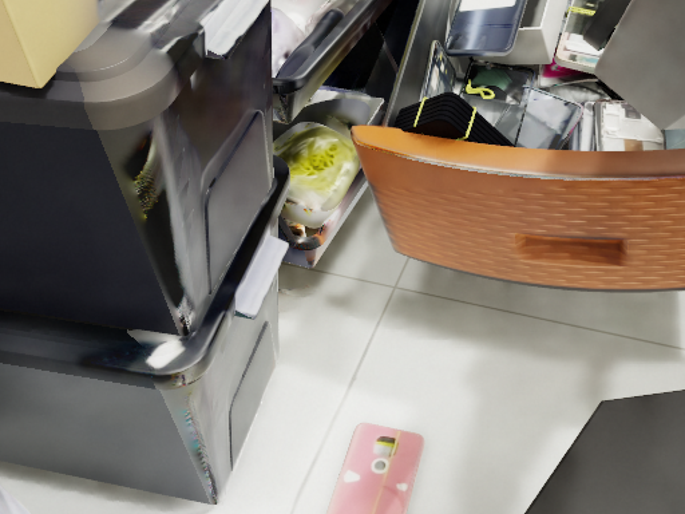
Q1. Depth to the pink phone back cover at <383, 479>, please. Report lengths in inches.
A1. 34.5 in

Q2. From the black tray at <359, 20>, how far is pixel <309, 127> in inches?
A2. 8.0 in

Q3. Please report the distance between the lens and the dark blue phone cover at <497, 15>. Report lengths in inches.
A3. 36.3 in

Q4. Between pixel <123, 107> and pixel <309, 127>, how much farther out is the latter in inches?
A4. 25.0 in

